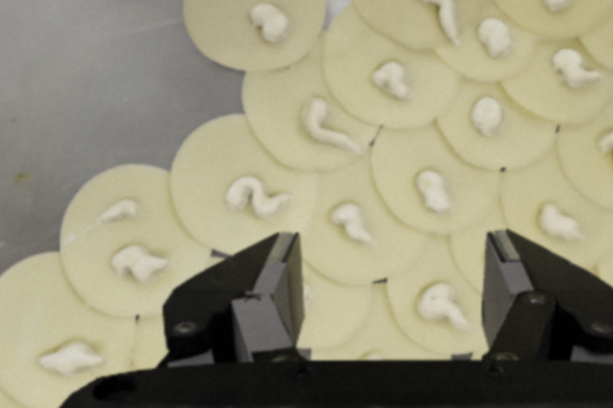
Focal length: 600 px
* **tool-frame up/down offset to the spot at pixel x=533, y=46:** 5 centimeters up
* **approach-axis distance from the gripper tips to the spot at pixel x=533, y=46:** 26 centimeters
* **the spot at pixel x=349, y=179 lateral offset from jaws:** 3 centimeters to the left
* **the spot at pixel x=349, y=179 depth (from camera):** 38 centimeters
* **side shift to align with the spot at pixel x=533, y=46:** 9 centimeters to the right
